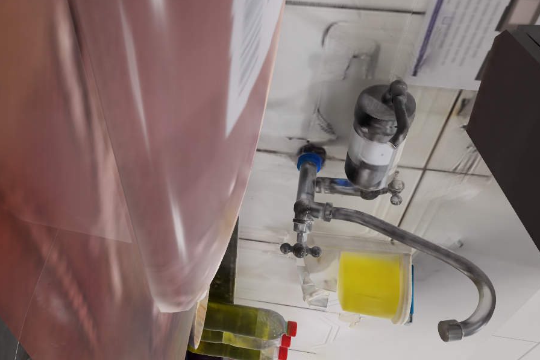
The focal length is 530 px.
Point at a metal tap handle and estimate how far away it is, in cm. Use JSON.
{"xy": [285, 248], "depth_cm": 70.6}
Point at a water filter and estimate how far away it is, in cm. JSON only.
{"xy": [383, 138], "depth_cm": 60.3}
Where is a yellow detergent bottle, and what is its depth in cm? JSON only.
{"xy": [269, 322], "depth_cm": 105.6}
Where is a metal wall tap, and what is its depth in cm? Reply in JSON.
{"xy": [305, 164], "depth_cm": 74.7}
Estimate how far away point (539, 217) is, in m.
0.061
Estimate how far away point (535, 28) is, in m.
0.071
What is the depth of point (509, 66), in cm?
6.9
